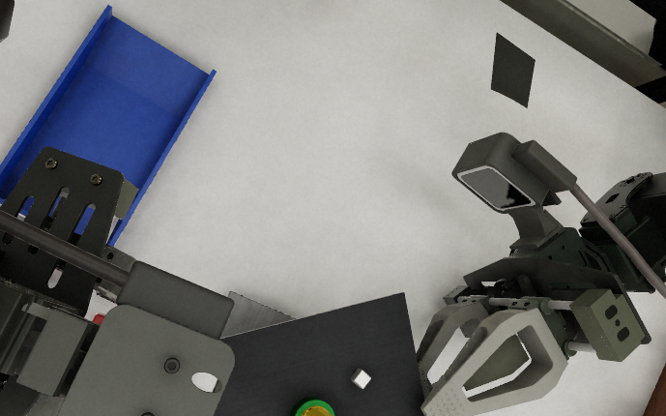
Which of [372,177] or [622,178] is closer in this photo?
[372,177]

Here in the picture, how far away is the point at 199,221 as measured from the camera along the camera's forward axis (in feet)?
1.401

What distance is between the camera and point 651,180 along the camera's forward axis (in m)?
0.429

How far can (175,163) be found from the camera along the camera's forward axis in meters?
0.426

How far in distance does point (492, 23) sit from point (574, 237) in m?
0.223

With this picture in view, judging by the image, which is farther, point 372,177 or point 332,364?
point 372,177

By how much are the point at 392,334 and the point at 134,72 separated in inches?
9.50

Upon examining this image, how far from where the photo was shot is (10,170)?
15.04 inches

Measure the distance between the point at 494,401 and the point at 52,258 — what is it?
242mm

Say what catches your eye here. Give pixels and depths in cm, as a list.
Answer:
- green ring [304,405]: 32.7 cm

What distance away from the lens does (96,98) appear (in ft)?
1.344

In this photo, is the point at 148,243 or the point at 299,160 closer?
the point at 148,243

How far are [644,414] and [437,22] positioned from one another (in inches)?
15.05

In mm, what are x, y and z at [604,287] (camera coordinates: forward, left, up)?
(341, -151, -44)

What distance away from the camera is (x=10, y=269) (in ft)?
0.884

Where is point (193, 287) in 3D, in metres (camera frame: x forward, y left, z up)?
(0.225, 0.050, -0.029)

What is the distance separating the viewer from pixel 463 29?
52.0 centimetres

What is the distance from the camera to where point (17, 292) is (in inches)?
8.76
